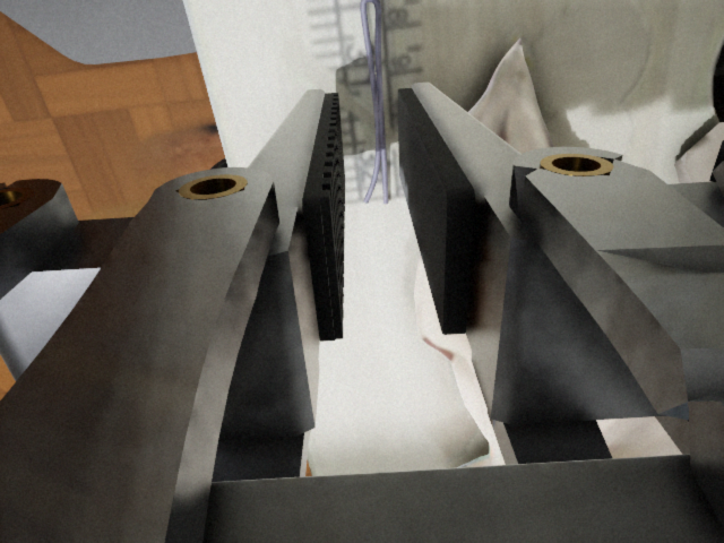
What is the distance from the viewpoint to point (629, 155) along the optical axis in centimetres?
13.0

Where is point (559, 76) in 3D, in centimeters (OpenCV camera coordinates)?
(4.9, -4.8, 11.9)

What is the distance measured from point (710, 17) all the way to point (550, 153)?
10.5 cm

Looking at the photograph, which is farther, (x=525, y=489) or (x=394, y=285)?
(x=394, y=285)

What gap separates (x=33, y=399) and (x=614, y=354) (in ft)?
0.153

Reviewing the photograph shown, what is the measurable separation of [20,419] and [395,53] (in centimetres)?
11.4

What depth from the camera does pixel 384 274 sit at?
14.8cm

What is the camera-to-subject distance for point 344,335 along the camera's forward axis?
16.1cm

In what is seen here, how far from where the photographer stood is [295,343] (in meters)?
0.046

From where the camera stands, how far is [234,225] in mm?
35

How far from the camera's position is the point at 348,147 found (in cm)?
12.8

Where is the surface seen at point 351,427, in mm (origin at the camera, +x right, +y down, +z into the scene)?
(-4, 60, 184)

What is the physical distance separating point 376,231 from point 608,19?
0.251ft

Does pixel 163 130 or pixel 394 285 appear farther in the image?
pixel 163 130

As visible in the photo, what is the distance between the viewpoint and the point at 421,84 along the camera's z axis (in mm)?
104

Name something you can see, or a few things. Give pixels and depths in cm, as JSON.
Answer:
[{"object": "thin purple-grey strands", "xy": [378, 92], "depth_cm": 11.8}]

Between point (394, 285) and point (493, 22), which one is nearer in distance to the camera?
point (493, 22)

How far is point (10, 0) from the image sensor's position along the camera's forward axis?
0.747 metres
